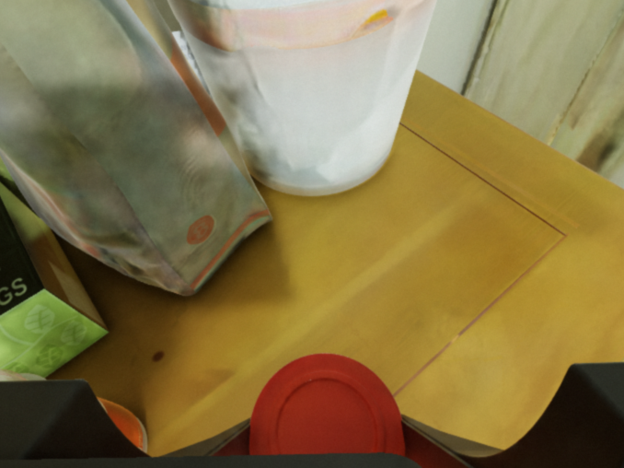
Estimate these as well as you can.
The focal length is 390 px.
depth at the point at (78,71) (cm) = 18.3
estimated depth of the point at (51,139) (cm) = 18.3
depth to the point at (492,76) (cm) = 92.1
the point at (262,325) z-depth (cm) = 29.7
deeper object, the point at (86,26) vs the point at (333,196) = point at (333,196)
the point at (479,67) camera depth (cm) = 91.8
